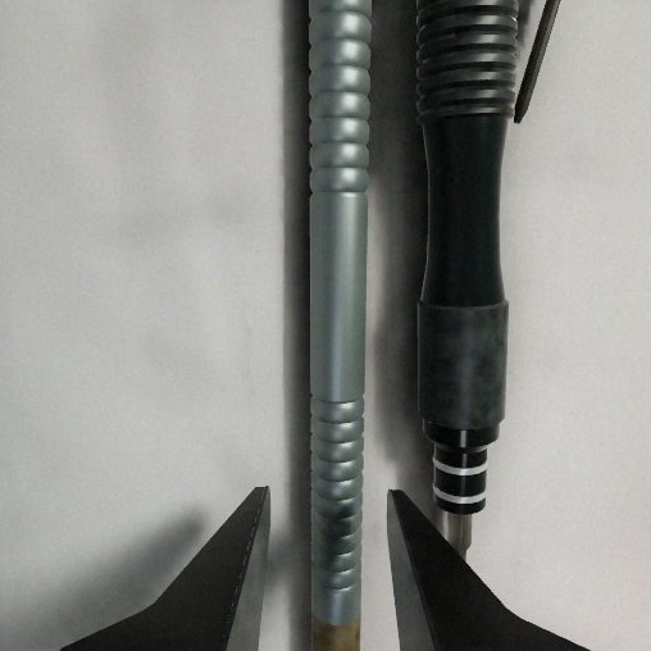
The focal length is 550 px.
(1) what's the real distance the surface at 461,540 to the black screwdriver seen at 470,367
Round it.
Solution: 3 centimetres
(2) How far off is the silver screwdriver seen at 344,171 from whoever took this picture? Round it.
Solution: 7 centimetres
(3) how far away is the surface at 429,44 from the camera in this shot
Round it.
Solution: 7 centimetres
